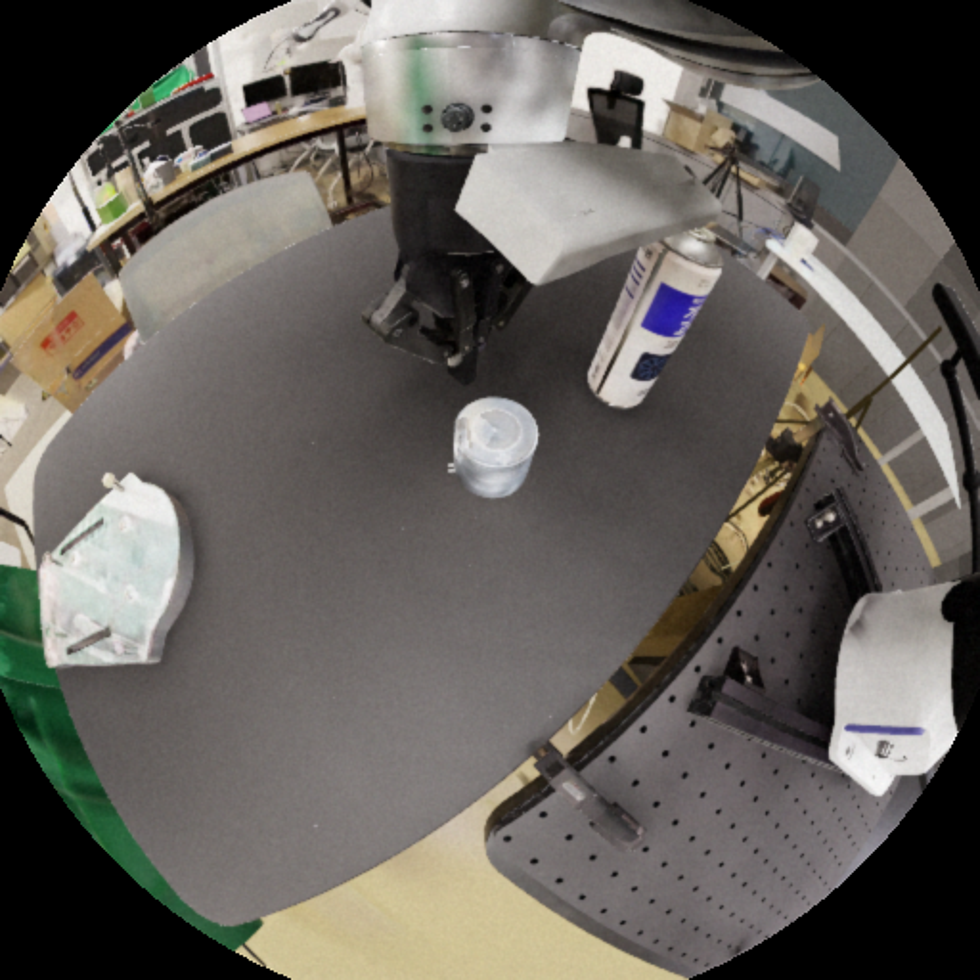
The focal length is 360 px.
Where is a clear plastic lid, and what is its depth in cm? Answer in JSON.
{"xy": [492, 423], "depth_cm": 24.6}
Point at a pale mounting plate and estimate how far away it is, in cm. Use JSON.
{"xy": [119, 600], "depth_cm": 19.0}
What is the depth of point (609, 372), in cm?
29.2
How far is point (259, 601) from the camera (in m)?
0.229
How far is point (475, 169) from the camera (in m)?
0.066
